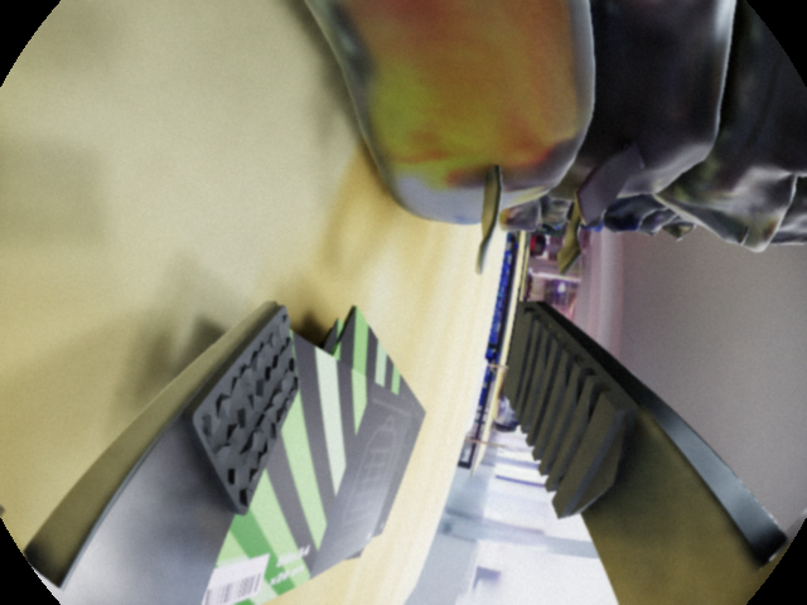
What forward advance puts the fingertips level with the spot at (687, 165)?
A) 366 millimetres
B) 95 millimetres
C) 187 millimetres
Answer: B
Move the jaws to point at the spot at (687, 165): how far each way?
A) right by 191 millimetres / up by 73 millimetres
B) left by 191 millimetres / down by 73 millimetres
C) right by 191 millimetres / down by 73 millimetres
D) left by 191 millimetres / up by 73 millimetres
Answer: A
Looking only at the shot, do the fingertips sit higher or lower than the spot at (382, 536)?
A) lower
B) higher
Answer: B
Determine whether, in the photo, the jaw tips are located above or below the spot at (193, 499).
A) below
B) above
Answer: B
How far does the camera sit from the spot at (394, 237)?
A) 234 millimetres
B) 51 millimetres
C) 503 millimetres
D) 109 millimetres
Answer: A
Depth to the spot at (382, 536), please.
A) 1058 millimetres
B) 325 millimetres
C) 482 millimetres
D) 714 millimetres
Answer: B
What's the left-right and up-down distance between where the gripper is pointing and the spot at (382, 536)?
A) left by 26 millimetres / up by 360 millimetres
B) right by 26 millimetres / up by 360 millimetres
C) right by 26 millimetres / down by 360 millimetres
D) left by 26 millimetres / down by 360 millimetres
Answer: D
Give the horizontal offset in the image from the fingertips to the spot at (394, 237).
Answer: left by 6 millimetres
